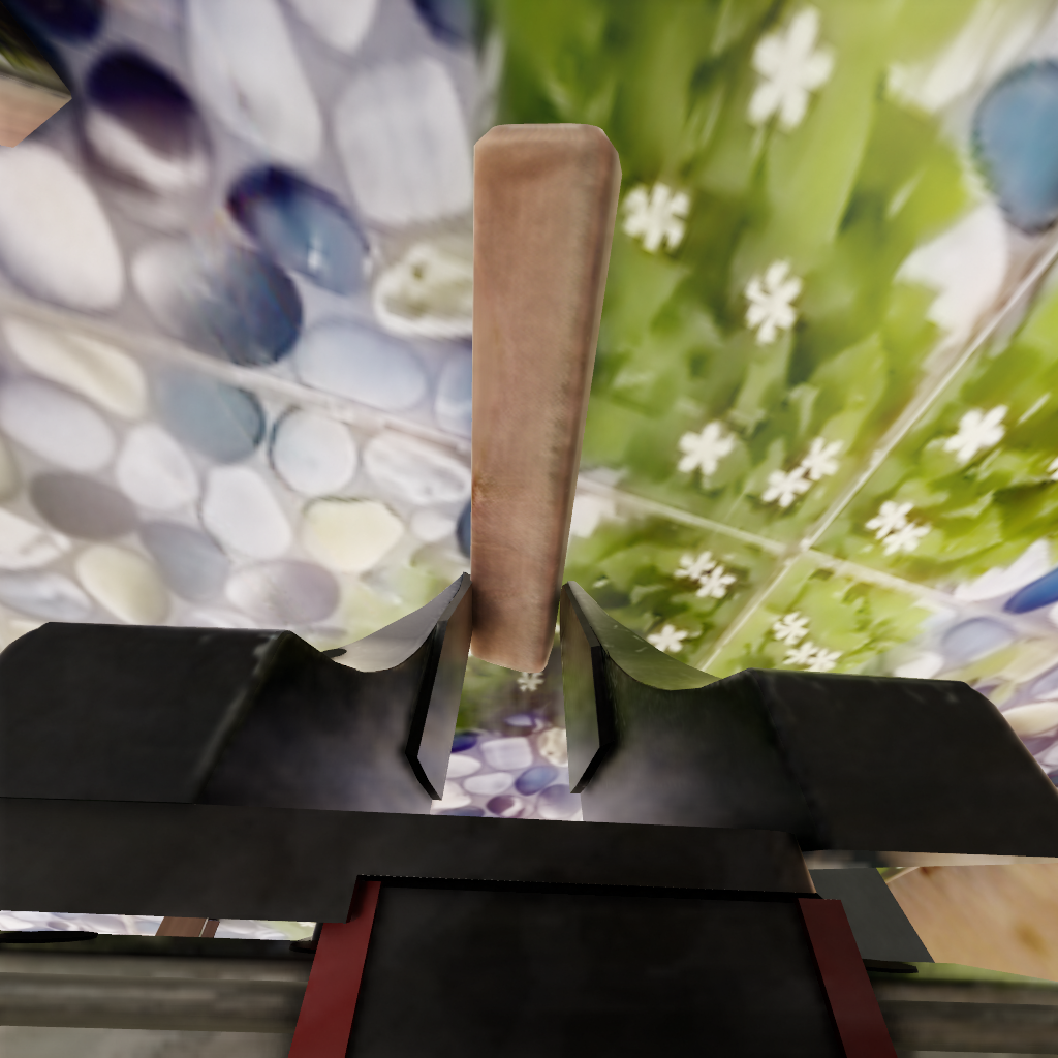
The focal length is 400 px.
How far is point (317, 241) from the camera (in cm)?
13.5
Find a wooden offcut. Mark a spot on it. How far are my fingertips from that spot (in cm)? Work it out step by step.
Where the fingertips would meet: at (517, 576), depth ≈ 14.2 cm
Wooden offcut: at (557, 226), depth ≈ 8.1 cm
Forward = object depth - fingertip depth = 8.1 - 14.2 = -6.1 cm
Right of the fingertips ≈ 1.0 cm
Down from the fingertips ≈ -7.8 cm
Total distance = sqrt(forward^2 + right^2 + down^2) = sqrt((-6.1)^2 + 1.0^2 + (-7.8)^2) = 10.0 cm
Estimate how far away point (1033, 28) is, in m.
0.114
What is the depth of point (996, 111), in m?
0.122
